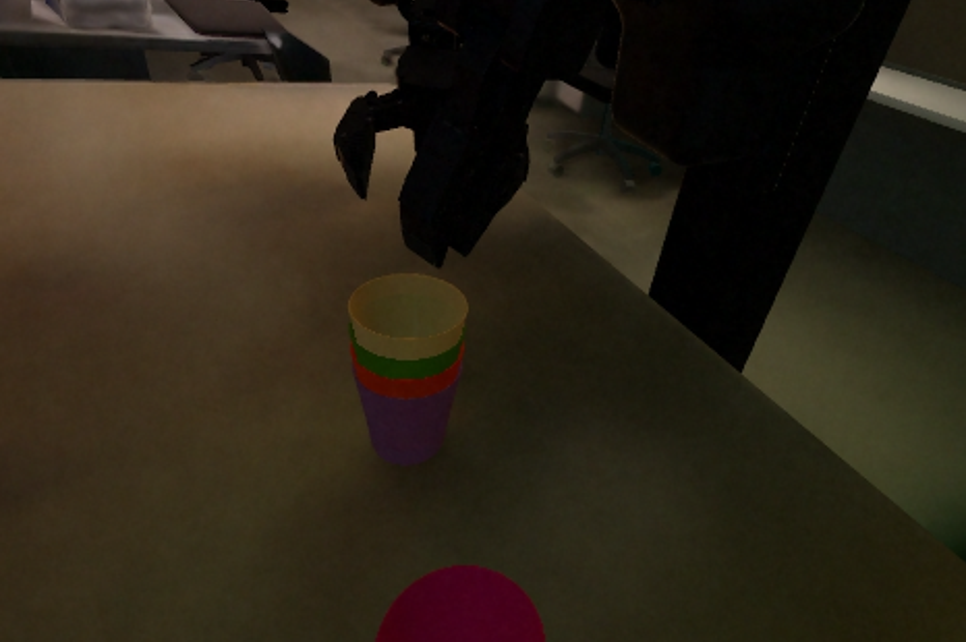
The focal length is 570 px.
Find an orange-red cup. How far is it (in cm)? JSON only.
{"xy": [434, 382], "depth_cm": 38.2}
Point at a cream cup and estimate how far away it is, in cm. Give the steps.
Position in the image: (401, 322)
Opposite edges: (350, 316), (465, 316)
Size in pixels = 465 - 350 = 115 px
True size ≈ 7.8 cm
Distance from the camera = focal length × true size / size in pixels = 570 × 7.8 / 115 = 38.7 cm
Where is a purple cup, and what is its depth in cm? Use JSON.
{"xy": [415, 440], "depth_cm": 41.6}
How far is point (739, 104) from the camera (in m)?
0.66
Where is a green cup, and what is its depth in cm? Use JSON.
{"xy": [405, 367], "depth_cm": 36.4}
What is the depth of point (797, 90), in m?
0.69
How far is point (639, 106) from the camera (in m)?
0.71
